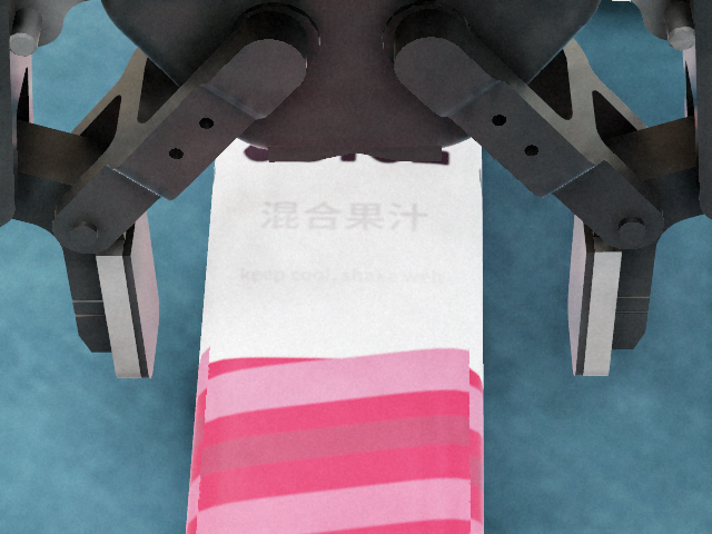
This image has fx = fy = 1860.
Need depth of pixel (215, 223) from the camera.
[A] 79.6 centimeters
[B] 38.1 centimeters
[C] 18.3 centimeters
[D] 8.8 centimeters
B
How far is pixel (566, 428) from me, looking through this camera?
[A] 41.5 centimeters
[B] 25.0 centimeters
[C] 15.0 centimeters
A
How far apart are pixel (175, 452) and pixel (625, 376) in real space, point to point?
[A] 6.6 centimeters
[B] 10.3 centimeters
B
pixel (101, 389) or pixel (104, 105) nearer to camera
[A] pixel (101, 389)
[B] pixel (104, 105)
B
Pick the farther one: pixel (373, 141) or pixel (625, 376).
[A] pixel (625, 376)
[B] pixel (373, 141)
A
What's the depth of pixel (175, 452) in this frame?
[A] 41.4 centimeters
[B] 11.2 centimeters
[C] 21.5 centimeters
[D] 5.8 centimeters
A
